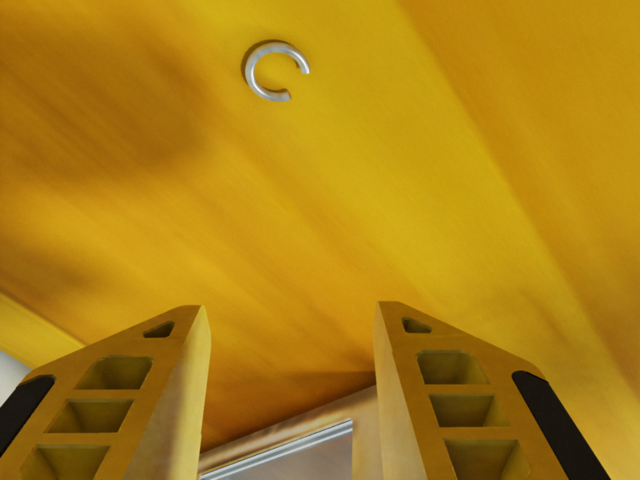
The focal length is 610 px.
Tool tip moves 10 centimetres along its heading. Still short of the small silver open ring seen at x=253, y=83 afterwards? No.
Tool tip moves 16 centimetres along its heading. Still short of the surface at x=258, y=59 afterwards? No.
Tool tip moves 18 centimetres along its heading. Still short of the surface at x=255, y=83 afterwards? No.
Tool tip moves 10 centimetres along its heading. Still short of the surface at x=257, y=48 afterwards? No.
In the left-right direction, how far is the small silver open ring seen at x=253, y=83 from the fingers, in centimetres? Approximately 1.4 centimetres left.
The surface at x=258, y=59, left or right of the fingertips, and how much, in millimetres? 12 millimetres left, approximately.
